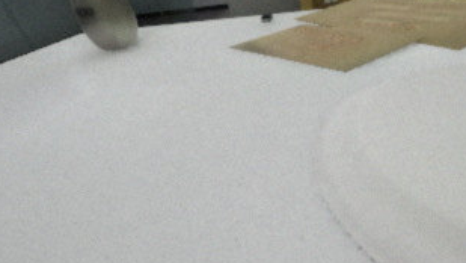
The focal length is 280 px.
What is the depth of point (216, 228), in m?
0.138
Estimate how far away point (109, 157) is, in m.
0.204
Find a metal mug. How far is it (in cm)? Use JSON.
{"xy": [109, 29], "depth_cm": 44.3}
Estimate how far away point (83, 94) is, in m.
0.322
